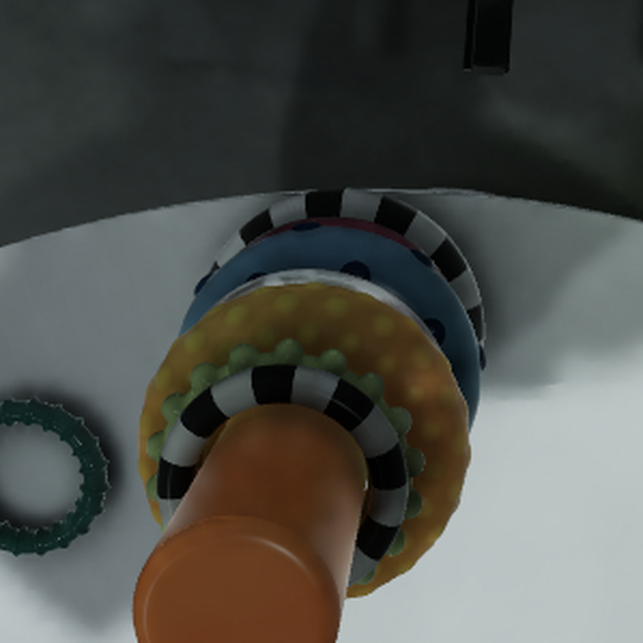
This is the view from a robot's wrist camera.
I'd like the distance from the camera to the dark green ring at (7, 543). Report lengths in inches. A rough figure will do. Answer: 16 in
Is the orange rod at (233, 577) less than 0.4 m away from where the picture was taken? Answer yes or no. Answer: yes
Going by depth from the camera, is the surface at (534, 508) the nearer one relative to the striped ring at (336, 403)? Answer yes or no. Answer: no
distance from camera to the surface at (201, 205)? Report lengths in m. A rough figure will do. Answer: 0.36 m
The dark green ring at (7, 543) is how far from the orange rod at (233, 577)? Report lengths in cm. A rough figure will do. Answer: 24 cm
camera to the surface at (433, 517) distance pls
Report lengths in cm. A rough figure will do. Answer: 25 cm
